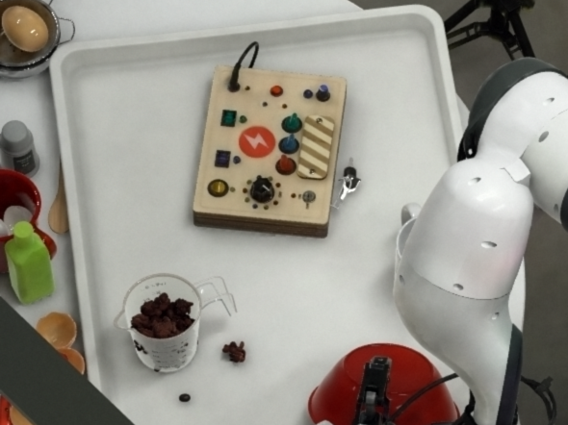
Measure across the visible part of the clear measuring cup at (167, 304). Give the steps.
Actual size ≈ 8.6 cm
Opposite edges: (141, 278), (198, 335)
Size in pixels = √((198 − 141)² + (335 − 278)²) = 81 px
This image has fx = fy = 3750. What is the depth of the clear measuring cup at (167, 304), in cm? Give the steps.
Distance from the camera = focal length × actual size / size in pixels = 3750 × 8.6 / 81 = 398.1 cm
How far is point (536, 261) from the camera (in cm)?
501.6
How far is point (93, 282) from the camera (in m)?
4.107
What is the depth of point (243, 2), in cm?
432.1
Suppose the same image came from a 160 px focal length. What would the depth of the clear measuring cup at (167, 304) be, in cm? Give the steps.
Distance from the camera = focal length × actual size / size in pixels = 160 × 8.6 / 81 = 17.0 cm
